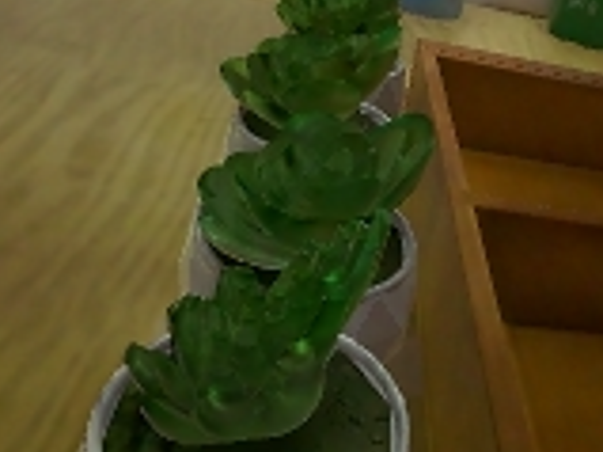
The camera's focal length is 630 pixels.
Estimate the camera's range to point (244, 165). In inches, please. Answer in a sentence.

As far as I can tell, point (244, 165) is 7 in from the camera.

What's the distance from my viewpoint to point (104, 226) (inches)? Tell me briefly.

Point (104, 226) is at a depth of 9 in.

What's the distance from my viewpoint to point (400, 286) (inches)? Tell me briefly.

Point (400, 286) lies at roughly 6 in from the camera.

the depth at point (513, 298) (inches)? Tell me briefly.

Point (513, 298) has a depth from the camera of 8 in.

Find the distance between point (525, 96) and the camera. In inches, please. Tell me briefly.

The range from the camera to point (525, 96) is 12 in.

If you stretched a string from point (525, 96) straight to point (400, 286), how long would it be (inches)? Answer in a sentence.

A straight line from point (525, 96) to point (400, 286) would be 7 in long.

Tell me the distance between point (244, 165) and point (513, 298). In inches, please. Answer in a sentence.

The actual distance between point (244, 165) and point (513, 298) is close to 4 in.

